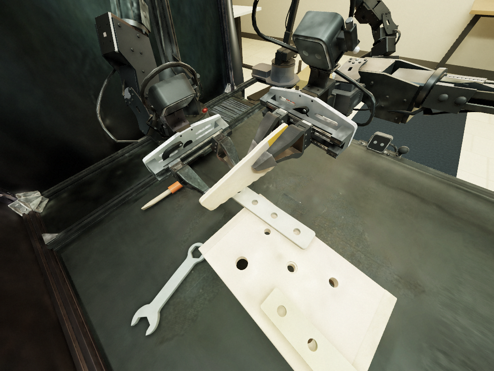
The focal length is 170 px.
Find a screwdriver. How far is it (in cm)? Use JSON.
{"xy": [164, 194], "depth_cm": 42.3}
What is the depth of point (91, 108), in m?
0.433
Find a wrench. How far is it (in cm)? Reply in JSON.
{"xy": [173, 282], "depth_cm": 30.8}
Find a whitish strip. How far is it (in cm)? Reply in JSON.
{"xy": [263, 209], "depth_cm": 25.0}
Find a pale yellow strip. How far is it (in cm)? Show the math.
Position in the image: (323, 355)
Endpoints: (295, 349), (316, 328)
Apparent span = sqrt((316 - 295)^2 + (349 - 328)^2) = 30 px
Actual span ≈ 2.8 cm
Distance = focal length * actual span / apparent span = 170 * 2.8 / 30 = 15.9 cm
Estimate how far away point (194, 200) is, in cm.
42.5
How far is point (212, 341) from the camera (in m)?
0.265
